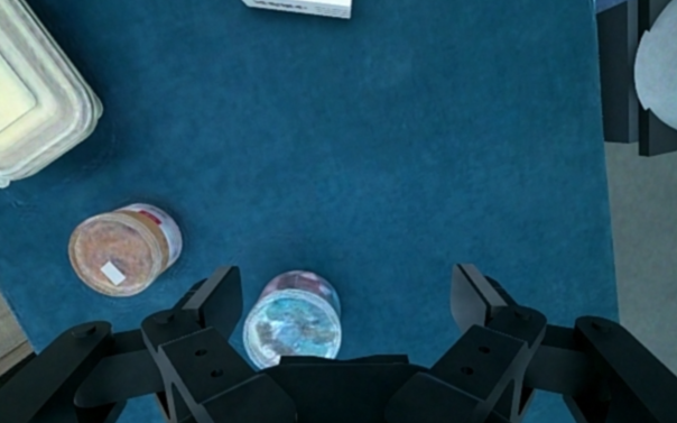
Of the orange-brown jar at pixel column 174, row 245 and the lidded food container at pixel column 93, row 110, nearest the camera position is the lidded food container.
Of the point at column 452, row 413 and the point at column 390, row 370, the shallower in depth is the point at column 452, row 413.
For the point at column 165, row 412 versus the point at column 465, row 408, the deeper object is the point at column 165, row 412.
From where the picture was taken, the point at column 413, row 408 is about 6cm away.
